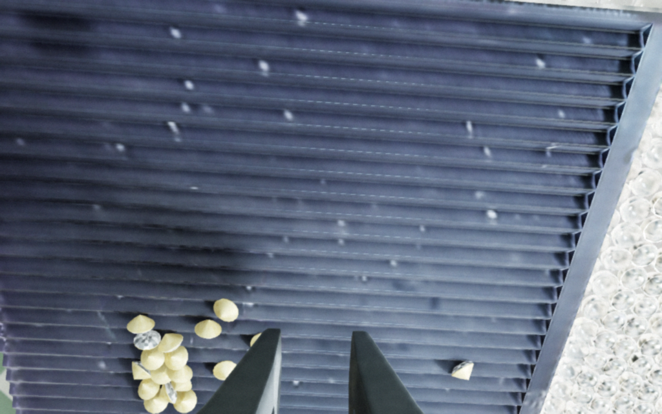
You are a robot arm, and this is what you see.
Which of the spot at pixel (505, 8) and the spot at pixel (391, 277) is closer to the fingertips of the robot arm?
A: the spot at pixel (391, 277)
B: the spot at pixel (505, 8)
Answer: A
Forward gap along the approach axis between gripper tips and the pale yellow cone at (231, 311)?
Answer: 0.7 inches
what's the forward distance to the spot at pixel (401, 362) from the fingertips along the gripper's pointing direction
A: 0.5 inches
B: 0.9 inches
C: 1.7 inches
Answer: B
